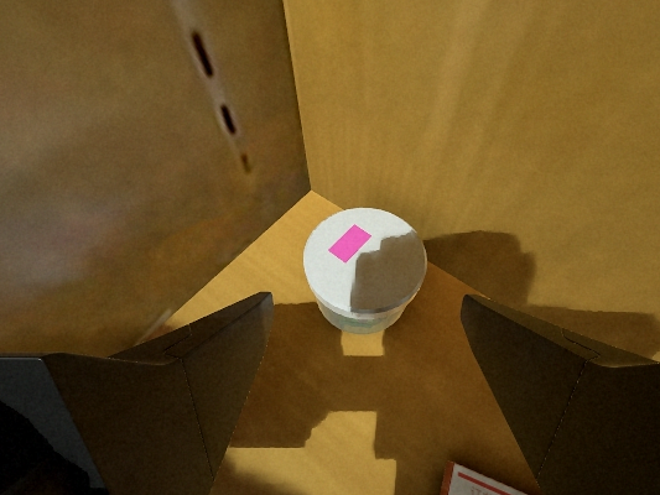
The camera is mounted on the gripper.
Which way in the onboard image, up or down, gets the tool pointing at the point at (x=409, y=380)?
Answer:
down
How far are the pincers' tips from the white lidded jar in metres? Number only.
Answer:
0.024
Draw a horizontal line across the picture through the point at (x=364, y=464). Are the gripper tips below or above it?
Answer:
above
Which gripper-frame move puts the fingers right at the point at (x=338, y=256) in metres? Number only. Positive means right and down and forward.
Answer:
[-0.012, -0.009, 0.032]
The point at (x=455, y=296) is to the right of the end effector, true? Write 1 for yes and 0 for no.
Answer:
1
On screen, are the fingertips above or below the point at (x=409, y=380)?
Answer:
above
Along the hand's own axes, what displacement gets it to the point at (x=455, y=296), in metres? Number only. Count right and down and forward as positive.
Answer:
[0.056, 0.025, 0.058]
